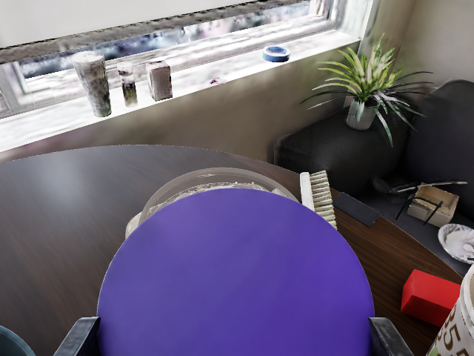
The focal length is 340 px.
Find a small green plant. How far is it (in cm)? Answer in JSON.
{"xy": [358, 119], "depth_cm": 114.7}
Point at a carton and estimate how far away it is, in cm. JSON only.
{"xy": [163, 88], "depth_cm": 93.7}
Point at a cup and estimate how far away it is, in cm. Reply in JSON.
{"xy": [95, 76], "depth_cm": 79.8}
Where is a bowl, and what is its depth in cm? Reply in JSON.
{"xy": [449, 233], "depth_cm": 117.0}
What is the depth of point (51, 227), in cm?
36.4
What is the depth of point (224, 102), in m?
1.104
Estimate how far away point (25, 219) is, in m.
0.371
